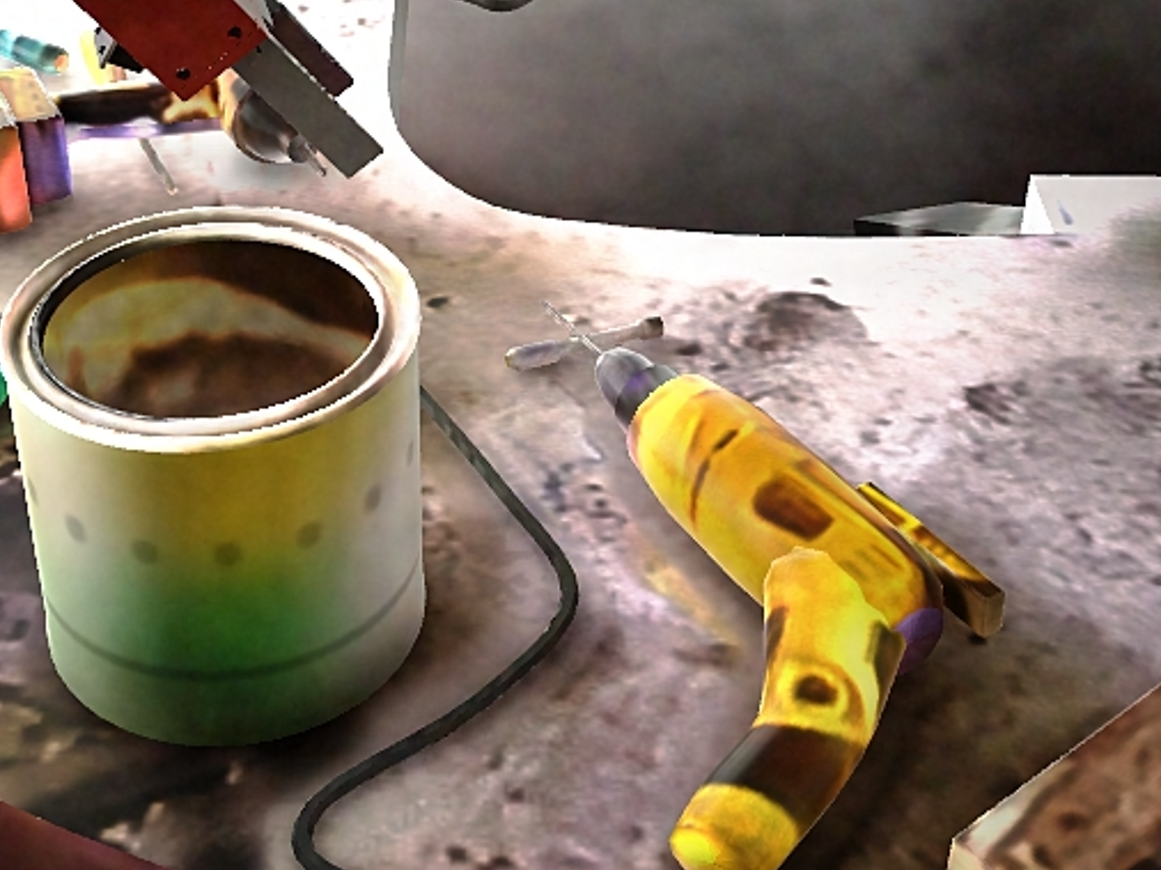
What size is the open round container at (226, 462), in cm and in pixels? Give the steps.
Actual span ≈ 21.8 cm
Opposite edges: (208, 207), (213, 745)
Span in the image = √((213 - 208)² + (745 - 207)²) = 538 px
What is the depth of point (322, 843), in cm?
65.7
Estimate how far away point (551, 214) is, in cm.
206.6
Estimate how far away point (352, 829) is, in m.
0.662
